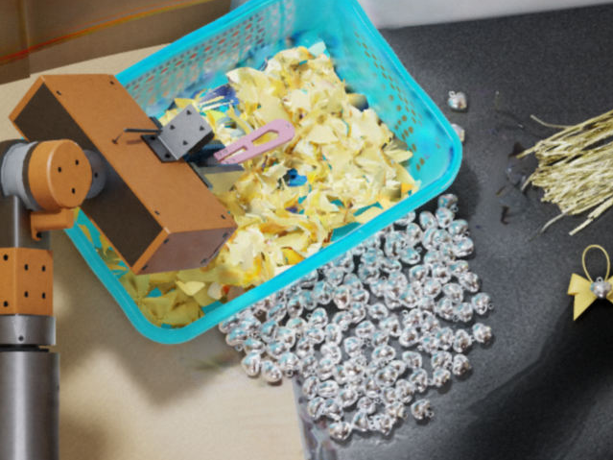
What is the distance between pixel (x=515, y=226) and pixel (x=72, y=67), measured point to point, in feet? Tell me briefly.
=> 1.2 ft or so.
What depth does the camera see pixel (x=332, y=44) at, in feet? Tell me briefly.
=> Roughly 7.7 ft from the viewpoint.
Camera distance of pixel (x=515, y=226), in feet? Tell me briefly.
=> 7.6 ft, roughly.
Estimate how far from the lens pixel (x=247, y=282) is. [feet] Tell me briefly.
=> That's 7.3 ft.
